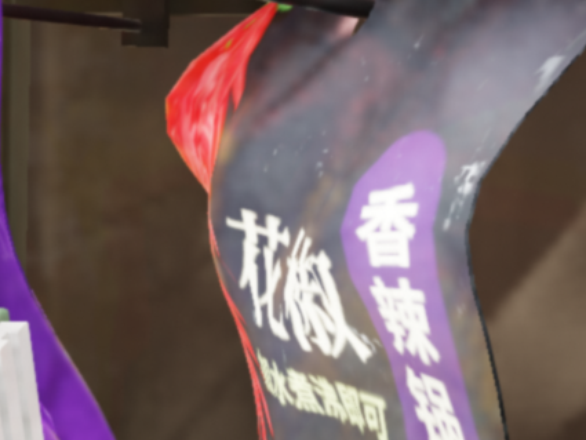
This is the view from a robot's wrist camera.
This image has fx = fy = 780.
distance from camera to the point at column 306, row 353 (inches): 7
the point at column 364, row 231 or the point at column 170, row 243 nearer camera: point at column 364, row 231
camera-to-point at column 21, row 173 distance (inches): 16
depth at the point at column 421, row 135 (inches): 5
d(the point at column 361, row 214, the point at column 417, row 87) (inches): 1
